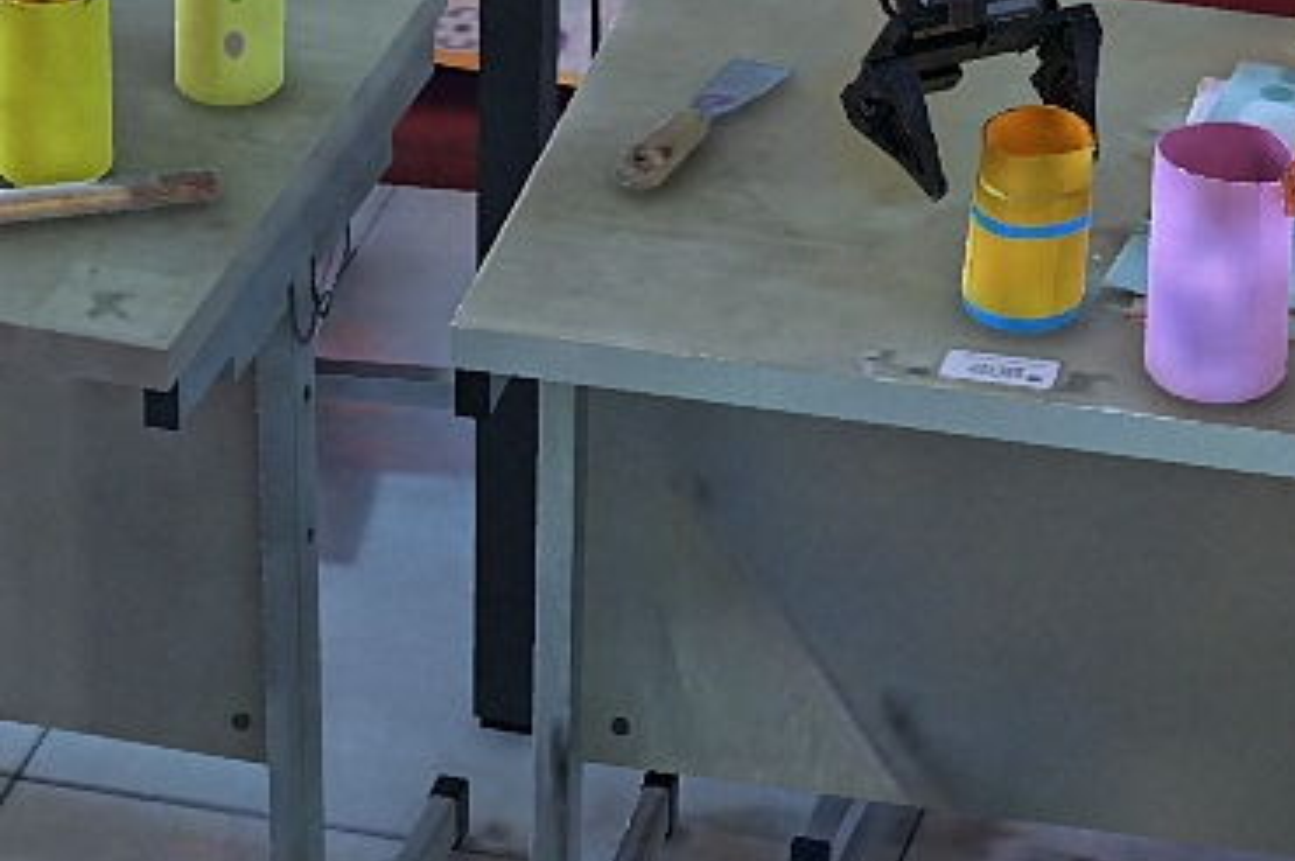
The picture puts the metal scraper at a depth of 4.07 meters.
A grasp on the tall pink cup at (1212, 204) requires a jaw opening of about 0.08 meters.
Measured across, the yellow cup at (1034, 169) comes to 0.07 meters.
